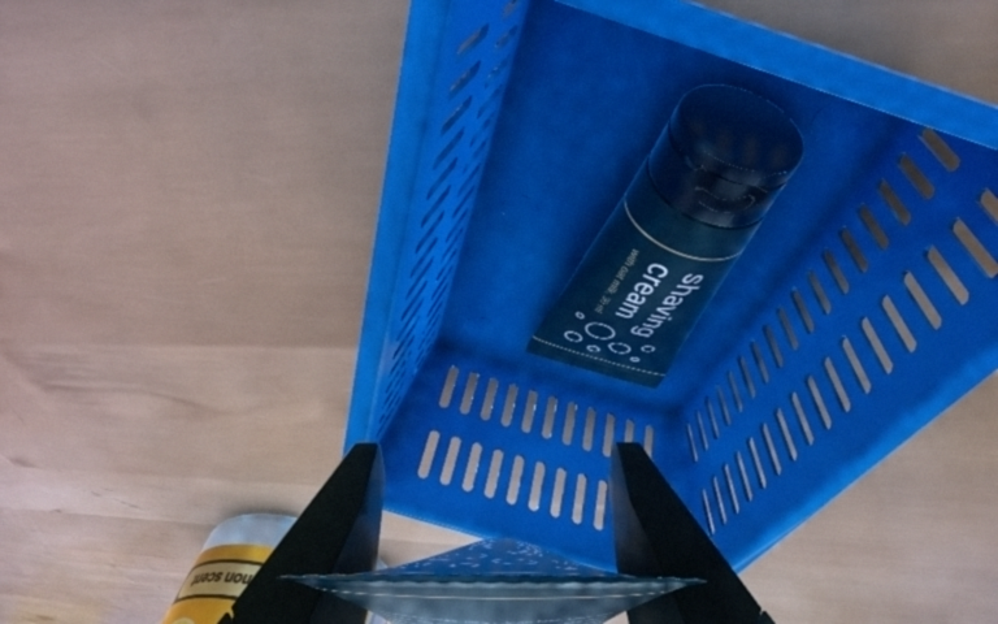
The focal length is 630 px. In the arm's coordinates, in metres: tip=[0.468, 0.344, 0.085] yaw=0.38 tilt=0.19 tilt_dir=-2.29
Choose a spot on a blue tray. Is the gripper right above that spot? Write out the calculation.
Blue tray: at (571, 76)
Spot straight below the gripper: (549, 201)
Error right in the picture ≈ 0.003 m
Error up in the picture ≈ 0.034 m
Picture right, in the arm's axes = (cos(yaw), sin(yaw)) = (cos(0.38), sin(0.38)) = (0.929, 0.371)
Picture up, in the arm's axes = (-sin(yaw), cos(yaw)) = (-0.371, 0.929)
Move = error right * picture right + error up * picture up = 0.003 * (0.929, 0.371) + 0.034 * (-0.371, 0.929) = (-0.010, 0.033) m
Target = tip + move = (0.468, 0.344) + (-0.010, 0.033) = (0.458, 0.377) m
Distance to move = sqrt((-0.010)^2 + 0.033^2) = 0.034 m
Lined up (within 0.02 m)? 0.034 >= 0.02, so no
